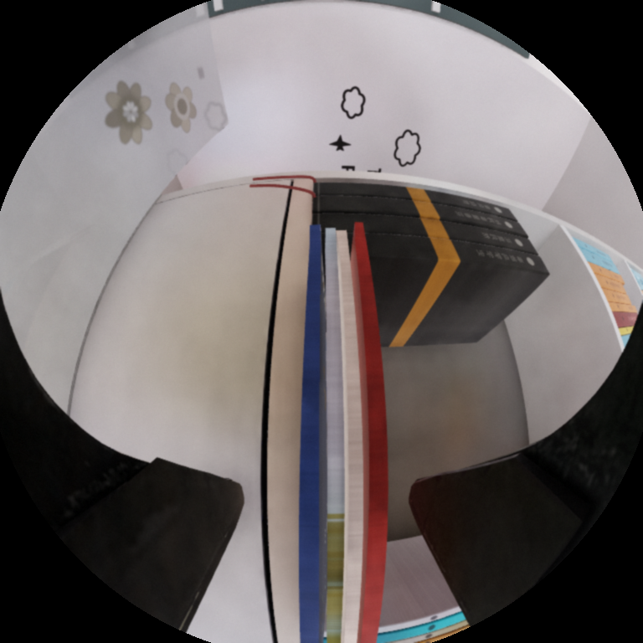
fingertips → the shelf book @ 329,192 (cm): 20.6
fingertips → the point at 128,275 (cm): 21.4
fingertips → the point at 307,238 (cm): 15.0
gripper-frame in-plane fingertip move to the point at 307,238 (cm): 1.1 left and 11.7 up
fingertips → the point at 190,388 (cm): 8.7
